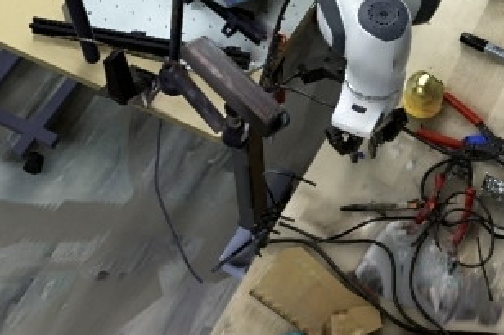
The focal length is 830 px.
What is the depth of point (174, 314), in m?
2.25
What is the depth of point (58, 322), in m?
2.28
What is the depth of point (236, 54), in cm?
160.6
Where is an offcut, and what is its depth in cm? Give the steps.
Location: (293, 301)
Edge pixels: (289, 322), (330, 273)
Apparent size = sqrt((330 - 289)^2 + (322 - 273)^2) = 64 px
True size: about 10.4 cm
Distance from the camera = focal length * true size / apparent size = 830 * 10.4 / 64 = 134.9 cm
